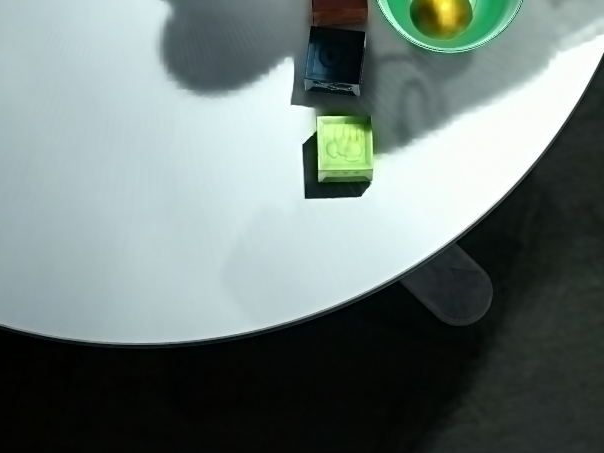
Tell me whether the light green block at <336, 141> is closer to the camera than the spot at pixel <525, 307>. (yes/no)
yes
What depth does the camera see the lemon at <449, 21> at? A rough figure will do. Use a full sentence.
The depth at the lemon at <449, 21> is 3.4 meters.
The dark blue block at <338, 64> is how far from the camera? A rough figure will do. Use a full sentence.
The dark blue block at <338, 64> has a depth from the camera of 3.4 meters.
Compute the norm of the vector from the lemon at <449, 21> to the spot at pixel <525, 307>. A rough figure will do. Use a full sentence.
The segment joining the lemon at <449, 21> and the spot at pixel <525, 307> has a length of 0.8 meters.
